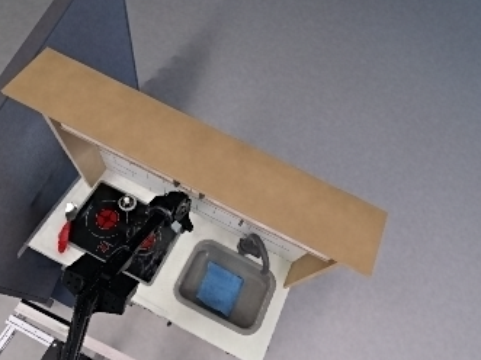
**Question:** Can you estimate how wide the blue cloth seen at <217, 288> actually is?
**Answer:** Around 105 mm, I'd say.

